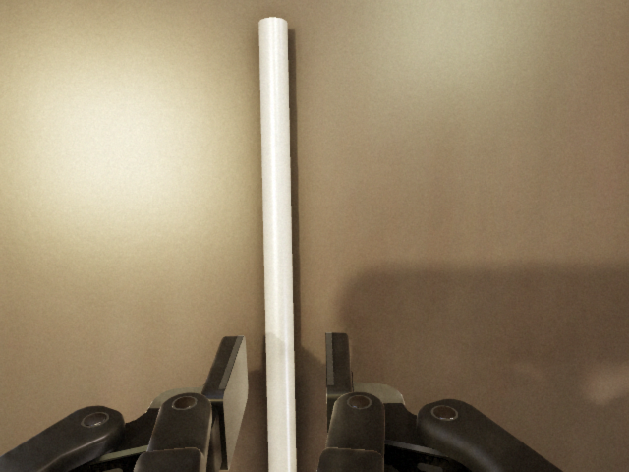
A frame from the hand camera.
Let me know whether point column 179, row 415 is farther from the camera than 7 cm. Yes.
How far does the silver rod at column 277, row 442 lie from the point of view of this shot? Depth: 17.9 cm.
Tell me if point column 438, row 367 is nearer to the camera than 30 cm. Yes.
